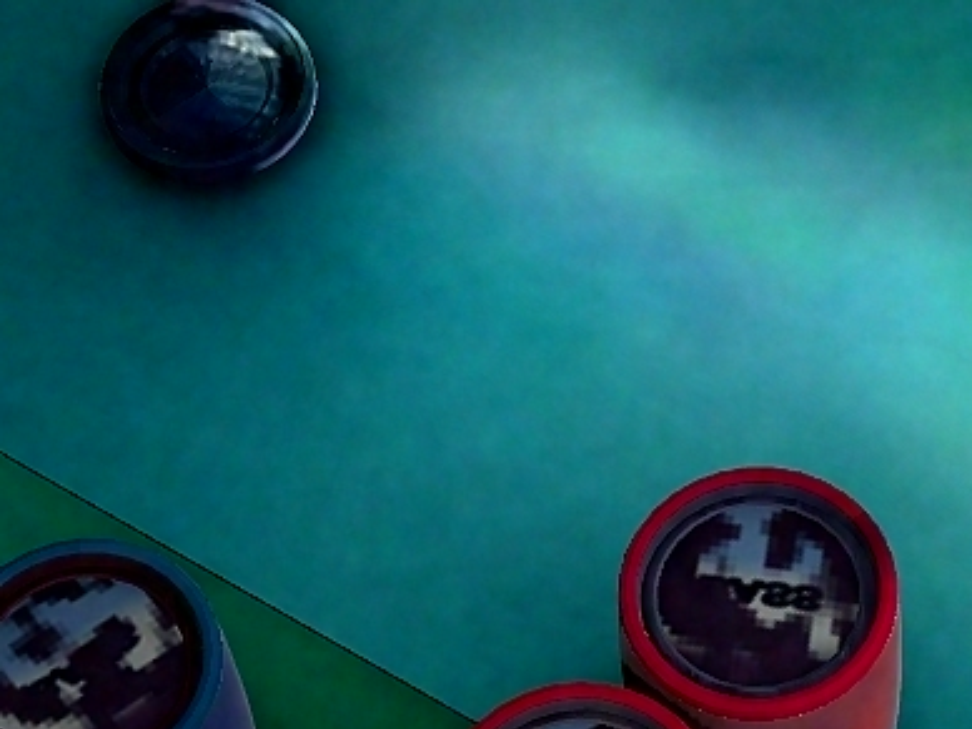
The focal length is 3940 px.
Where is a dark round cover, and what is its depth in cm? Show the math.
Pixel: (184, 124)
Edge pixels: (100, 92), (315, 92)
Size in the image = 315 - 100 = 215 px
Real size ≈ 6.6 cm
Depth = focal length · real size / size in the image = 3940 · 6.6 / 215 = 120.9 cm
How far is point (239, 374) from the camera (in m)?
1.18
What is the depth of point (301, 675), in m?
1.14
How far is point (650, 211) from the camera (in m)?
1.21
